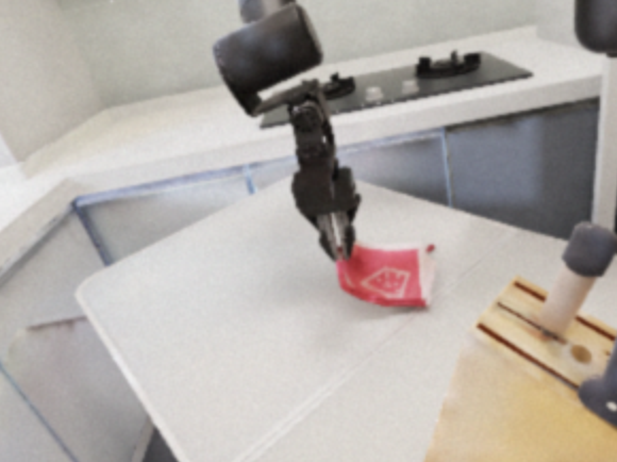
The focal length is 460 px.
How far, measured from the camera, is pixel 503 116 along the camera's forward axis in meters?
1.119

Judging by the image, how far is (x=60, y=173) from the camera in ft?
4.096

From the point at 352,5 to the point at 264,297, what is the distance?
1190 millimetres

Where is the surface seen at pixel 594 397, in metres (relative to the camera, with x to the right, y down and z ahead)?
(0.157, 0.089, 0.233)

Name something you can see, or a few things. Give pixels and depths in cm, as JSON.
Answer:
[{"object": "red cloth", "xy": [386, 282], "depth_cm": 68.7}]

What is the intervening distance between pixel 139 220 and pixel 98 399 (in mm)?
456

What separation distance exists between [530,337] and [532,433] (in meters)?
0.062

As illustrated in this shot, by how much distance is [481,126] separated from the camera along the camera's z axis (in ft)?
3.665

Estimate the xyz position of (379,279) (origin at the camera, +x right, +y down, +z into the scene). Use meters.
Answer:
(0.116, 0.073, 0.688)

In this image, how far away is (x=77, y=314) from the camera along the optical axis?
1194mm

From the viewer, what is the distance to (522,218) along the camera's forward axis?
124.3 cm

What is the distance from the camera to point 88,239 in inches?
51.01

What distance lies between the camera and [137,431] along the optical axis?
1.337m

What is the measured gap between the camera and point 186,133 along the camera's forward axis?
1.351 meters

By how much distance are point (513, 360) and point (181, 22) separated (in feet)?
5.332
